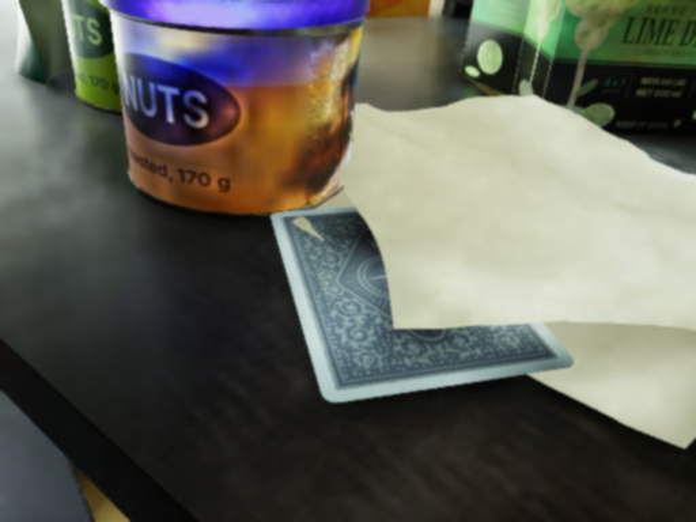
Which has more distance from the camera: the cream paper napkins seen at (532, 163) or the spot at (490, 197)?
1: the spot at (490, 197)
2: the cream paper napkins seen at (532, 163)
2
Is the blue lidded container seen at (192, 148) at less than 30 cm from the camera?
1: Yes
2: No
1
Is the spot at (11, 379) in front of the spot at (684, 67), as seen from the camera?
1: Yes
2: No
1
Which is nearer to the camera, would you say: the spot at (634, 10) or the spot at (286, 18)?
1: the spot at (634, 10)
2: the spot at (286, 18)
2
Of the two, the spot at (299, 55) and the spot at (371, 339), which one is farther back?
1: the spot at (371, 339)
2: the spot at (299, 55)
2
